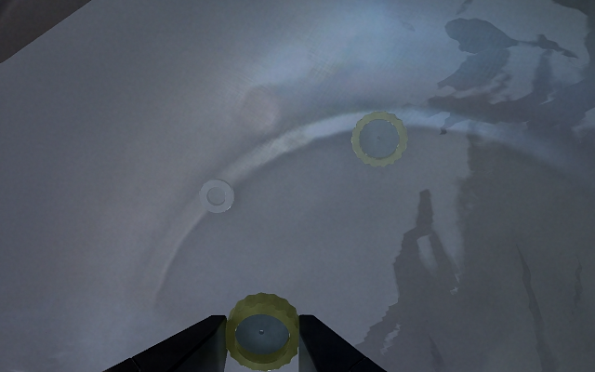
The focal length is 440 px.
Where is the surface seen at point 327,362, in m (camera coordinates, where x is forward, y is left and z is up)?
(0.083, -0.006, -0.033)

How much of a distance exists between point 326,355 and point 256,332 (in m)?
0.039

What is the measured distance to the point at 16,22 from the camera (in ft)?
0.404

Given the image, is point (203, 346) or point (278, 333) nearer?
point (203, 346)

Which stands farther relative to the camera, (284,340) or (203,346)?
(284,340)

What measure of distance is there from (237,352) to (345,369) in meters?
0.048

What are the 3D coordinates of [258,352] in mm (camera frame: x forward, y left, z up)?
(123, 11, -46)

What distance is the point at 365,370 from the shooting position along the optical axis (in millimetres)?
78

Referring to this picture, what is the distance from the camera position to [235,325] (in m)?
0.117

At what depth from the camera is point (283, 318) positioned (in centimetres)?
11.6

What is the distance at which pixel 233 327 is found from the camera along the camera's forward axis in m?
0.117

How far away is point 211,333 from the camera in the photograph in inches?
4.02

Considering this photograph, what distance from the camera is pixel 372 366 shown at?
80 mm

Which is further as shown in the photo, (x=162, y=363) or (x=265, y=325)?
(x=265, y=325)

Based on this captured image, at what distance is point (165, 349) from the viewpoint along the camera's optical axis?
0.091 meters

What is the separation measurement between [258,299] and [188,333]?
0.071 ft

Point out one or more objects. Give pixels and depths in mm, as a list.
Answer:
- yellow ring cap (266, 302): 117 mm
